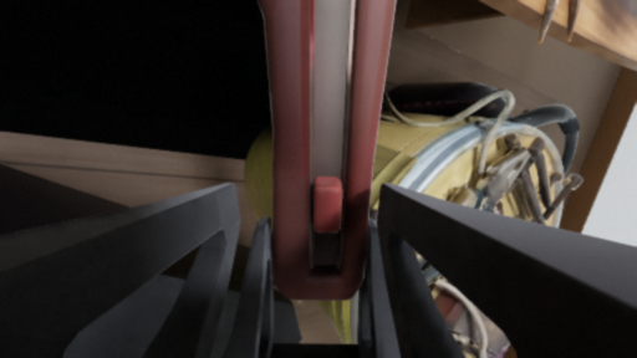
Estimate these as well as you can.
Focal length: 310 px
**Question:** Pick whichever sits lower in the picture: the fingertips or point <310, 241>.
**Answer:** point <310, 241>

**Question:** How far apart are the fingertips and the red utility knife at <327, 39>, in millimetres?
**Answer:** 45 millimeters

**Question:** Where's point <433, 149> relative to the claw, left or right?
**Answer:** right

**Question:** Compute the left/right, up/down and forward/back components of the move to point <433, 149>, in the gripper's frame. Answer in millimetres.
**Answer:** 123 millimeters to the right; 74 millimeters down; 224 millimeters forward

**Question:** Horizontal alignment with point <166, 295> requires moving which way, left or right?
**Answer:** left

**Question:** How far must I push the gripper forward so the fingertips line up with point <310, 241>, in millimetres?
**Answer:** 10 millimeters

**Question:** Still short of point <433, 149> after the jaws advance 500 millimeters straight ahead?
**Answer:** no

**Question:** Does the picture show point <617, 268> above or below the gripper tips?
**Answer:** below

